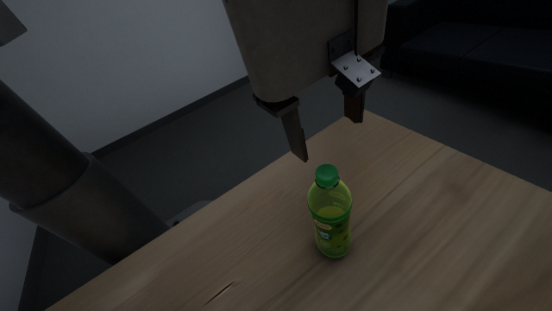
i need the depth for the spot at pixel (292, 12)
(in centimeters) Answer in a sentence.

The spot at pixel (292, 12) appears at a camera distance of 15.7 cm.

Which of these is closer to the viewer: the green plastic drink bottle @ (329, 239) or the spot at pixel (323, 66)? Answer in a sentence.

Of the green plastic drink bottle @ (329, 239) and the spot at pixel (323, 66), nearest the camera position is the spot at pixel (323, 66).

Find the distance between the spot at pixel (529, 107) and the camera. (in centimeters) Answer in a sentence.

From the viewpoint of this photo, the spot at pixel (529, 107) is 143.3 cm away.

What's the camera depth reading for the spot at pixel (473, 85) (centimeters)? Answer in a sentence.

The range from the camera to the spot at pixel (473, 85) is 161.6 cm.

